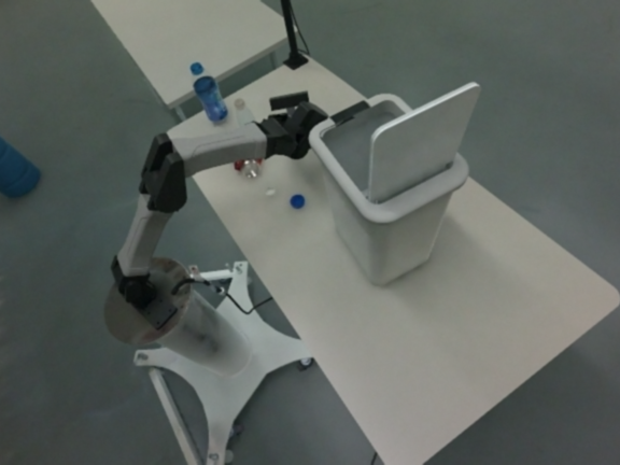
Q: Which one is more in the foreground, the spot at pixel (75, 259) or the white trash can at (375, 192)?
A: white trash can at (375, 192)
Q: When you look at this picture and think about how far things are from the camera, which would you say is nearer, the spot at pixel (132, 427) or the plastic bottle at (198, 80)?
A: plastic bottle at (198, 80)
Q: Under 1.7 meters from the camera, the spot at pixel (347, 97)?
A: yes
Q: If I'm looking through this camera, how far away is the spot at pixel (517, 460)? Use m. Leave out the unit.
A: 1.29
